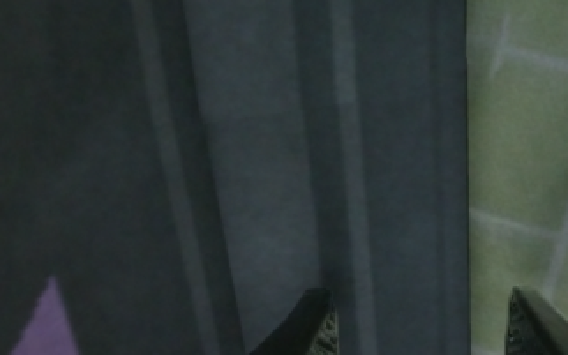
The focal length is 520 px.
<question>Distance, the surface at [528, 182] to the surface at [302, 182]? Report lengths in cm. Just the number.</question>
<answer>5.1</answer>
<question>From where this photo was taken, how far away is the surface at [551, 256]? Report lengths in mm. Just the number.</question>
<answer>112</answer>
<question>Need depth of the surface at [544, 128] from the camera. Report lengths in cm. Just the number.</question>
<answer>10.2</answer>
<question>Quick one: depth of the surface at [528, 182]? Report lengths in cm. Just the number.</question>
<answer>10.9</answer>
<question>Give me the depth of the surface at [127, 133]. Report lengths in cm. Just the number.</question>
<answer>9.7</answer>
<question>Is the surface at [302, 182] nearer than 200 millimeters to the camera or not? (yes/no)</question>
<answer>yes</answer>
